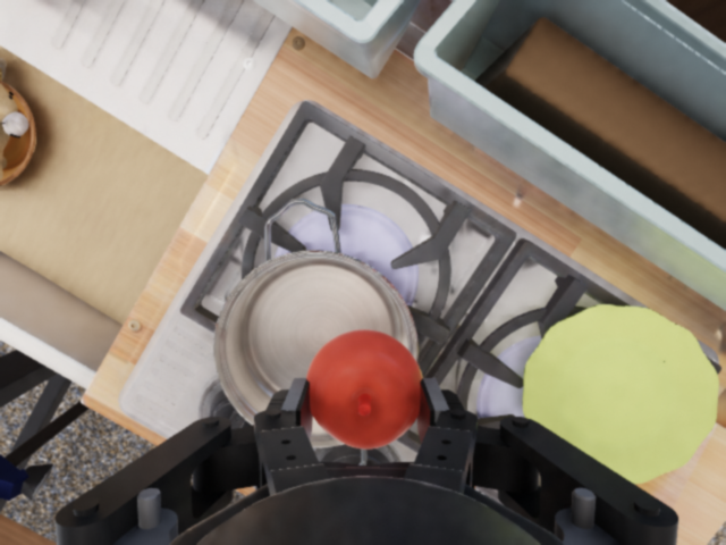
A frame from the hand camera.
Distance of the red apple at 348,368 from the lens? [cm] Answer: 19.1
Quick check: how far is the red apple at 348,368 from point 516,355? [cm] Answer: 14.4
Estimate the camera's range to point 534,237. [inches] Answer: 11.8
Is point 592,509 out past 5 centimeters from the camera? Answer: Yes.
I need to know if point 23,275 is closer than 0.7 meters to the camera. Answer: Yes.
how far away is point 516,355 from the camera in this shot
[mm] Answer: 300
